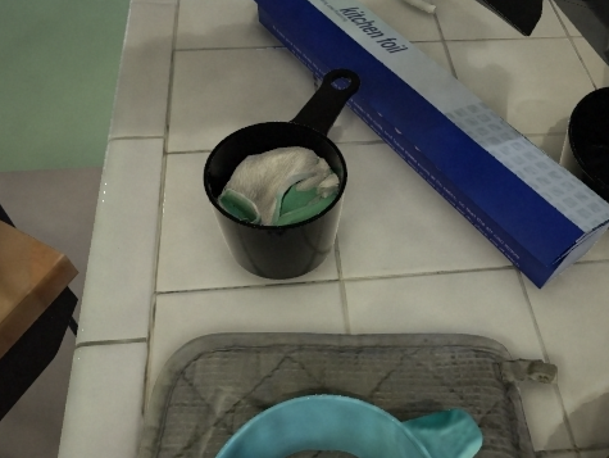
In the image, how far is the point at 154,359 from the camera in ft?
0.963

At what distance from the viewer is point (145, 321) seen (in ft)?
1.006

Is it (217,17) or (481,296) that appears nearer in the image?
(481,296)

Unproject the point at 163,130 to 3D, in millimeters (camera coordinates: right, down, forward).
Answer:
(-101, -71, 393)

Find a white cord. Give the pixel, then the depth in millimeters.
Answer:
[413, 1], 472 millimeters

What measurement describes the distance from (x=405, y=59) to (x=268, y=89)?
0.113 m

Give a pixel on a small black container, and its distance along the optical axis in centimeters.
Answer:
[313,239], 28.5 centimeters

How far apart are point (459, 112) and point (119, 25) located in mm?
1907

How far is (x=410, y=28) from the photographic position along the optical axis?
46.0 centimetres

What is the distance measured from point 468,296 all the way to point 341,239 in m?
0.087

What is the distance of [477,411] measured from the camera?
26.4 centimetres

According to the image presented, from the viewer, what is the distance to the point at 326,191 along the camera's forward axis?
298 mm

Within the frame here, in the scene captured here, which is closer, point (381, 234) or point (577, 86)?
point (381, 234)

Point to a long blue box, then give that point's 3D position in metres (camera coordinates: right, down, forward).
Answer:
(551, 212), at (0.134, -0.009, 0.278)

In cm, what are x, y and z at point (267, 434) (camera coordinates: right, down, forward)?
(-1.6, 8.8, 22.3)

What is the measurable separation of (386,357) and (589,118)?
0.742 ft

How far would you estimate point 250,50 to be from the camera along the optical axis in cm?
44.3

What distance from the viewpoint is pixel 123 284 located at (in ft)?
1.052

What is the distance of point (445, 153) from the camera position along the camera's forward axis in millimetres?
324

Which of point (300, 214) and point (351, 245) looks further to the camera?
point (351, 245)
